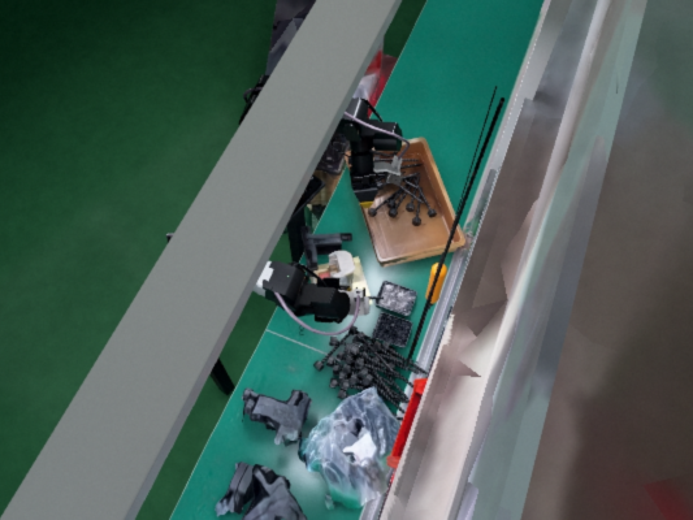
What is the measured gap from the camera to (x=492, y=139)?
1983mm

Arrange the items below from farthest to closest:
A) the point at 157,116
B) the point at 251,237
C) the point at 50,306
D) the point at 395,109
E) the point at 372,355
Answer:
the point at 157,116
the point at 50,306
the point at 395,109
the point at 372,355
the point at 251,237

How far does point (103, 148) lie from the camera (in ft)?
9.362

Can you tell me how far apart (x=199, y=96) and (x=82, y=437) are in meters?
2.585

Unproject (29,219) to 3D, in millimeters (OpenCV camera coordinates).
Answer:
(-1336, -173, 2682)

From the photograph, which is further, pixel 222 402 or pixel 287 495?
pixel 222 402

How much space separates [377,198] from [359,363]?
1.776 ft

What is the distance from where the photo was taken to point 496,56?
2150mm

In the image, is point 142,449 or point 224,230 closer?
point 142,449

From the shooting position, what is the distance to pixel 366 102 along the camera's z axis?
4.859 ft

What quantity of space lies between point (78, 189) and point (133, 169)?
24.1cm

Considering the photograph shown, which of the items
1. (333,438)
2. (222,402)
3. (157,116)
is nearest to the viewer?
(333,438)

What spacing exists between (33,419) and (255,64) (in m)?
1.866

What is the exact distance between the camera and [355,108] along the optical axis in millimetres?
1446

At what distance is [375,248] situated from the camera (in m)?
1.725

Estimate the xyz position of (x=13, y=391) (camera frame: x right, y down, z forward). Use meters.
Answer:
(-1.223, 0.485, 2.341)

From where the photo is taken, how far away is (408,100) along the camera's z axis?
205.4 cm

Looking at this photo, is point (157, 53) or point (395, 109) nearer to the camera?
point (395, 109)

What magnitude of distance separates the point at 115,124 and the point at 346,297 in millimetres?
2055

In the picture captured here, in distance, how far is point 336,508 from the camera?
147.5cm

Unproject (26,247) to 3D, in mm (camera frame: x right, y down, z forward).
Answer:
(-1315, -51, 2619)

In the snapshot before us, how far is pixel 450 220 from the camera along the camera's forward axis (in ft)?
5.891

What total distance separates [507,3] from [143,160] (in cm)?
167.2
